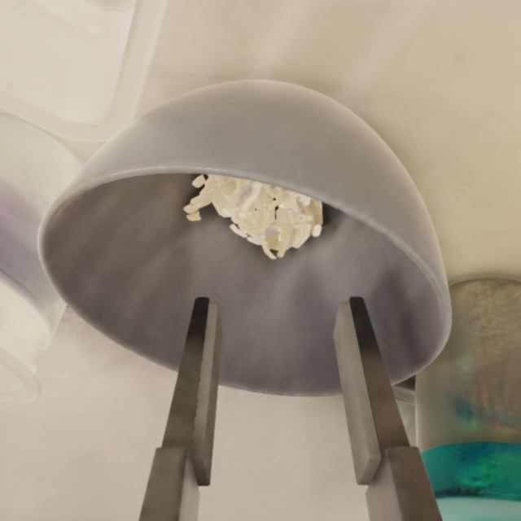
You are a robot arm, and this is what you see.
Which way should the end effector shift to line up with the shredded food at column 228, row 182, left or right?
To bring the tool in line with the shredded food at column 228, row 182, nudge it left.
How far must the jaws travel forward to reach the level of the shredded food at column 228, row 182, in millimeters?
For the fingertips to be even with the shredded food at column 228, row 182, the arm must advance 75 mm.
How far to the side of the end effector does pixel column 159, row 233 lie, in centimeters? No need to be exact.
The side offset from the fingertips to pixel column 159, row 233 works out to 6 cm left.
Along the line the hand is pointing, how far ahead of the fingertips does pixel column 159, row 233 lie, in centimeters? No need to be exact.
Pixel column 159, row 233 lies ahead of the gripper tips, along the gripper axis, by 7 cm.
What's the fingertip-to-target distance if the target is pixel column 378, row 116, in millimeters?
From the end effector fingertips to pixel column 378, row 116 it is 96 mm.
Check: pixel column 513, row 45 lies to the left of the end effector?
No.
